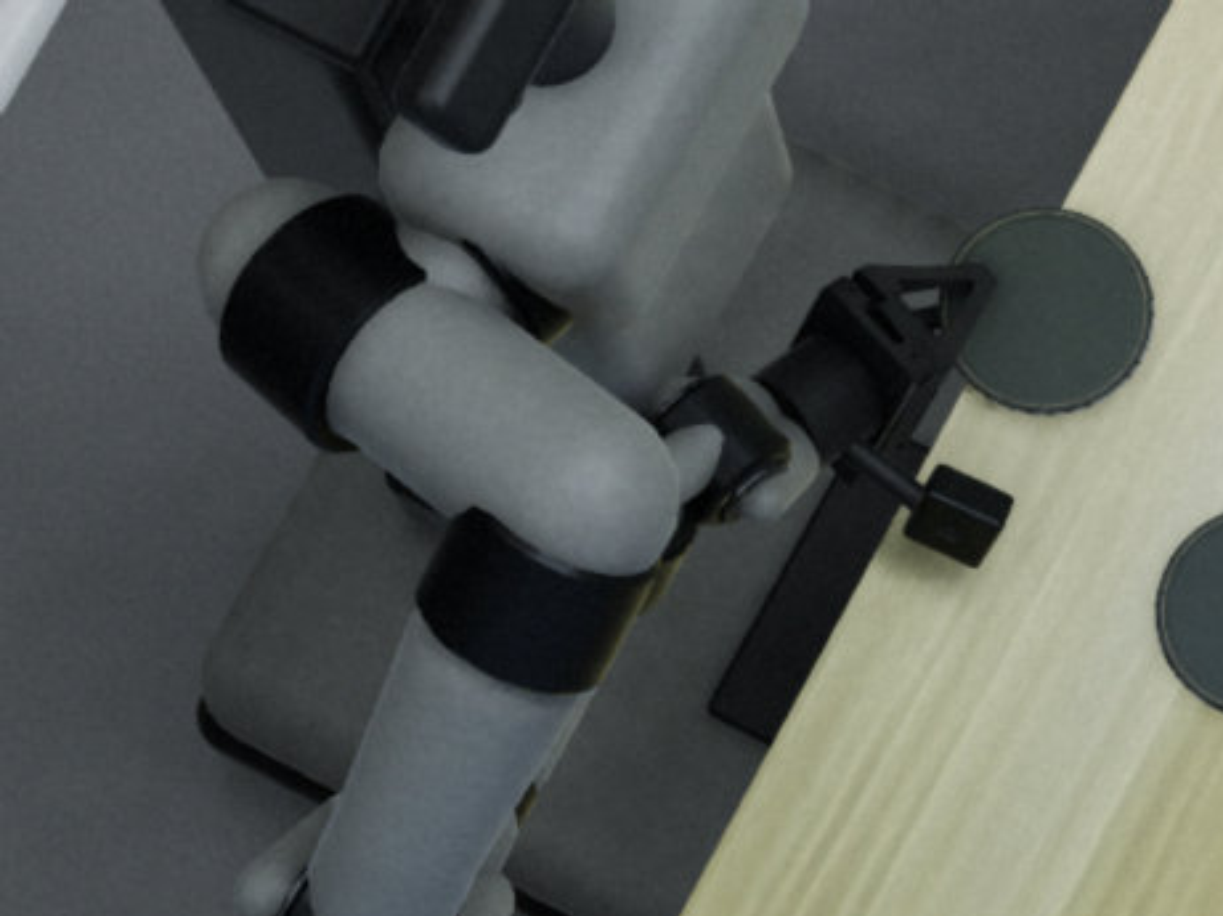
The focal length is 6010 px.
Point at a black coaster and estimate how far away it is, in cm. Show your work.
Pixel: (1059, 343)
Endpoints: (1048, 207), (1058, 413)
Size in pixels = √((1058 − 1048)² + (413 − 207)²) = 206 px
Actual size ≈ 10.6 cm
Distance = focal length × actual size / size in pixels = 6010 × 10.6 / 206 = 309.3 cm
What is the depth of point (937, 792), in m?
2.930
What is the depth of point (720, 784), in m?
3.498
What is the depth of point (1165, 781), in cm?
292.3
